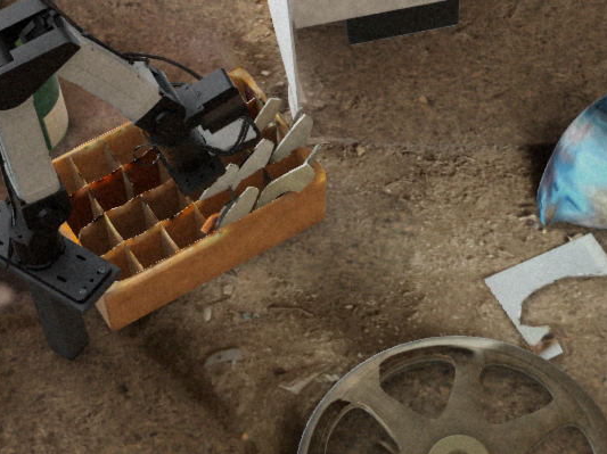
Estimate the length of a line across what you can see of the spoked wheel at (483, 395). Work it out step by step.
Real span ≈ 35.2 cm
Edges: (325, 395), (589, 395)
Apparent span = 589 - 325 = 264 px
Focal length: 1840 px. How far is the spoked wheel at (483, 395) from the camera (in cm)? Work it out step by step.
Distance = focal length * real span / apparent span = 1840 * 35.2 / 264 = 245.3 cm
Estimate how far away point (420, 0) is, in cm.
283.9
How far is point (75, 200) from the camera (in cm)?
265.5
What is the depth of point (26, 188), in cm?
228.6
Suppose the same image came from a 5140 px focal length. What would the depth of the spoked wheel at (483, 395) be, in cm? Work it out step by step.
Distance = focal length * real span / apparent span = 5140 * 35.2 / 264 = 685.3 cm
